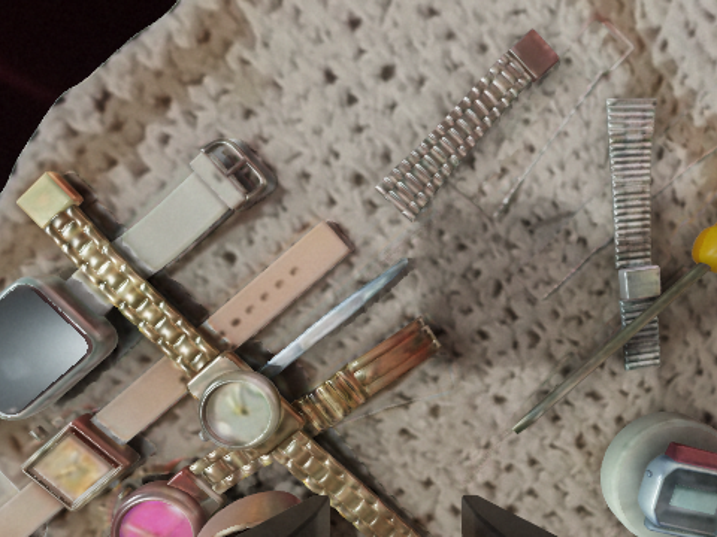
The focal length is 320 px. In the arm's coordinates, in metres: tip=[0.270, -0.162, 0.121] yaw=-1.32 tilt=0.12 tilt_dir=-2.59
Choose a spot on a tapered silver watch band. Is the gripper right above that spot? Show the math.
Tapered silver watch band: at (432, 166)
Where the gripper would land: (390, 399)
Offset right in the image ~ 0.017 m
Offset up in the image ~ 0.098 m
Image right, in the arm's axes = (cos(yaw), sin(yaw)) = (cos(-1.32), sin(-1.32)) = (0.248, -0.969)
Image up, in the arm's axes = (-sin(yaw), cos(yaw)) = (0.969, 0.248)
Move = offset right * image right + offset up * image up = 0.017 * (0.248, -0.969) + 0.098 * (0.969, 0.248) = (0.099, 0.008) m
Goal = tip + move = (0.270, -0.162) + (0.099, 0.008) = (0.369, -0.154) m
Length of the move = sqrt(0.099**2 + 0.008**2) = 0.099 m
Lined up (within 0.02 m)? 0.099 >= 0.02, so no
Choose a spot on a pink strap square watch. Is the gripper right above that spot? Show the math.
Pink strap square watch: at (84, 473)
Where the gripper would land: (390, 399)
Offset right in the image ~ -0.122 m
Offset up in the image ~ -0.025 m
Image right, in the arm's axes = (cos(yaw), sin(yaw)) = (cos(-1.32), sin(-1.32)) = (0.248, -0.969)
Image up, in the arm's axes = (-sin(yaw), cos(yaw)) = (0.969, 0.248)
Move = offset right * image right + offset up * image up = -0.122 * (0.248, -0.969) + (-0.025) * (0.969, 0.248) = (-0.054, 0.112) m
Goal = tip + move = (0.270, -0.162) + (-0.054, 0.112) = (0.216, -0.050) m
Length of the move = sqrt((-0.054)**2 + 0.112**2) = 0.124 m
Lined up (within 0.02 m)? 0.124 >= 0.02, so no
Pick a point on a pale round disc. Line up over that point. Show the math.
Pale round disc: at (659, 425)
Where the gripper would land: (390, 399)
Offset right in the image ~ 0.112 m
Offset up in the image ~ -0.008 m
Image right, in the arm's axes = (cos(yaw), sin(yaw)) = (cos(-1.32), sin(-1.32)) = (0.248, -0.969)
Image up, in the arm's axes = (-sin(yaw), cos(yaw)) = (0.969, 0.248)
Move = offset right * image right + offset up * image up = 0.112 * (0.248, -0.969) + (-0.008) * (0.969, 0.248) = (0.020, -0.111) m
Goal = tip + move = (0.270, -0.162) + (0.020, -0.111) = (0.290, -0.273) m
Length of the move = sqrt(0.020**2 + (-0.111)**2) = 0.113 m
Lined up before moving (within 0.02 m)? 0.113 >= 0.02, so no
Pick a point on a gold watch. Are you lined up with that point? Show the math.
Gold watch: at (253, 410)
Where the gripper would land: (390, 399)
Offset right in the image ~ -0.053 m
Offset up in the image ~ 0.002 m
Image right, in the arm's axes = (cos(yaw), sin(yaw)) = (cos(-1.32), sin(-1.32)) = (0.248, -0.969)
Image up, in the arm's axes = (-sin(yaw), cos(yaw)) = (0.969, 0.248)
Move = offset right * image right + offset up * image up = -0.053 * (0.248, -0.969) + 0.002 * (0.969, 0.248) = (-0.011, 0.052) m
Goal = tip + move = (0.270, -0.162) + (-0.011, 0.052) = (0.259, -0.110) m
Length of the move = sqrt((-0.011)**2 + 0.052**2) = 0.053 m
Lined up (within 0.02 m)? 0.053 >= 0.02, so no
